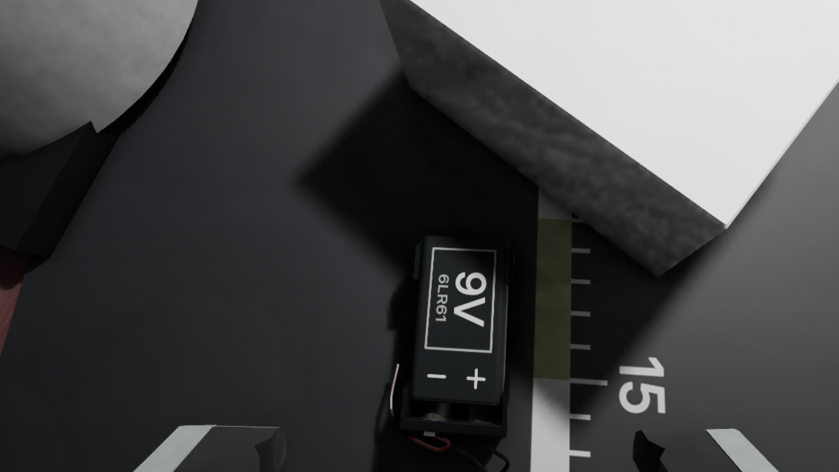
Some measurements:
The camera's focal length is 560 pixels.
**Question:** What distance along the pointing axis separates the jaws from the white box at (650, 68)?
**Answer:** 4.8 cm ahead.

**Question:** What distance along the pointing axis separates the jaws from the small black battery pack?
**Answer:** 6.9 cm ahead.

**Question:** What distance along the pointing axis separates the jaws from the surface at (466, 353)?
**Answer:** 6.8 cm ahead.

